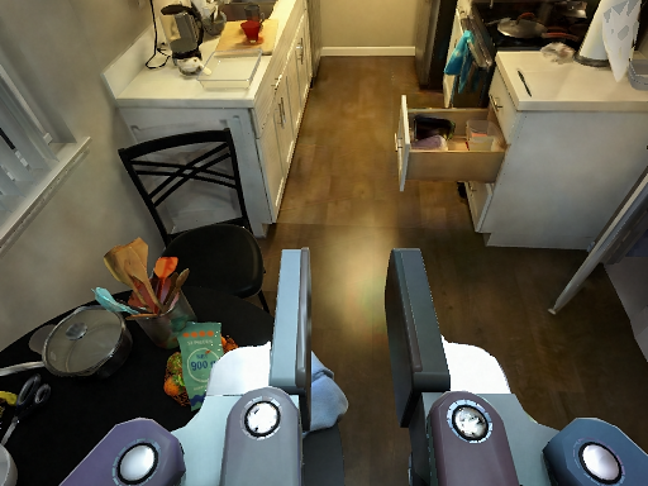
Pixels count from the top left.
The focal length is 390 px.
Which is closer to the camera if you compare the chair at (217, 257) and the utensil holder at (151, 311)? utensil holder
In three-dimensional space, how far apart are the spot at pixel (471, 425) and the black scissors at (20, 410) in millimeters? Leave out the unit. 1255
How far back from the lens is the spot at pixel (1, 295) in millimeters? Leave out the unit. 1233
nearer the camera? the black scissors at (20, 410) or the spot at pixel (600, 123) black scissors at (20, 410)
